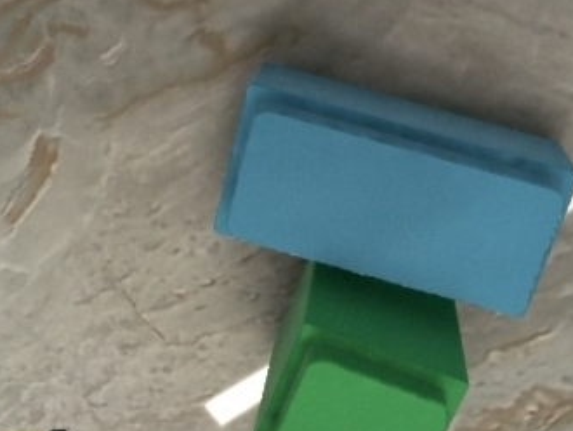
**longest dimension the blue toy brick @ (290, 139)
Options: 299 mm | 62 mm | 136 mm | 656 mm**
62 mm

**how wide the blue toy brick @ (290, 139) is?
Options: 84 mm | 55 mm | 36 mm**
36 mm

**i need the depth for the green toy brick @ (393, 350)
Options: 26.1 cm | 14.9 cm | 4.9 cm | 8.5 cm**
14.9 cm

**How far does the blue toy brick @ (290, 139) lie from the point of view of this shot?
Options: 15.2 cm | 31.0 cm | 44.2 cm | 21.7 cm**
15.2 cm

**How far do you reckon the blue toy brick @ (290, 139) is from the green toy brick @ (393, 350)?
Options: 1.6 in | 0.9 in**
1.6 in

